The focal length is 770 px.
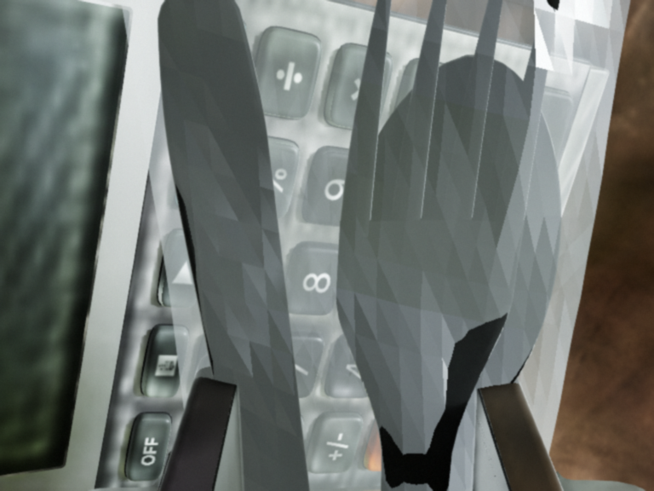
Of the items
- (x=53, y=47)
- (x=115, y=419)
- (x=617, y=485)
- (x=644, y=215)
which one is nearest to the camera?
(x=617, y=485)

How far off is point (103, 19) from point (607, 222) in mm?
122

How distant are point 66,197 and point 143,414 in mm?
45

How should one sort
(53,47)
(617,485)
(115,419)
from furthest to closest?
(115,419) → (53,47) → (617,485)

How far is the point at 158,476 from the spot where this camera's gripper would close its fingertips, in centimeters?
4.9

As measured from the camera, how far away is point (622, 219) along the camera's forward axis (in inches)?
7.06

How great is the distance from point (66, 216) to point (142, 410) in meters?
0.041

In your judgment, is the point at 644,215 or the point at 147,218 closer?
the point at 147,218

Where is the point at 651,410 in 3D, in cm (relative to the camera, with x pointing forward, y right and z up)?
(18.9, 7.9, -4.0)

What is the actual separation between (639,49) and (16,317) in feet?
0.435

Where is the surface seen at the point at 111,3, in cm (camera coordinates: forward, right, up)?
(11.4, -3.2, 3.6)

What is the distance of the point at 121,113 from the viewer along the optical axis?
0.121 meters

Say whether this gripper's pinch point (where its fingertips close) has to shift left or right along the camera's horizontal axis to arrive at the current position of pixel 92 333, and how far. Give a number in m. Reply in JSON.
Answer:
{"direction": "left", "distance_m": 0.044}

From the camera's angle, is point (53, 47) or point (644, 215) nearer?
point (53, 47)

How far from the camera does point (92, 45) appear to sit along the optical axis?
0.376 feet

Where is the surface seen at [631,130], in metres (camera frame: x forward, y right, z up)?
(0.169, 0.067, 0.025)

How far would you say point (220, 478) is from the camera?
3.61 inches

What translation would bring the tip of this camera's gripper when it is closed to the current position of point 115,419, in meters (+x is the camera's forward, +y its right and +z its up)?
(0.021, -0.043, -0.007)

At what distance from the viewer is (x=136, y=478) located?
0.146m

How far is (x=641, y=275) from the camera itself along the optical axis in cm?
18.5

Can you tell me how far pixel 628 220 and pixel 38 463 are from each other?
0.446 ft

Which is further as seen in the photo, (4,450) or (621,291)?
(621,291)

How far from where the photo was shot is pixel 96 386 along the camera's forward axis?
0.450ft

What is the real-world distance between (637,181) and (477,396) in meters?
0.093

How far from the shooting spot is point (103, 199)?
125 millimetres

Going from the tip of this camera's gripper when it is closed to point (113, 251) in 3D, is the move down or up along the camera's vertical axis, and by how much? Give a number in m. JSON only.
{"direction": "up", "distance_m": 0.023}

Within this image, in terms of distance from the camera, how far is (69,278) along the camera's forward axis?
0.414 feet
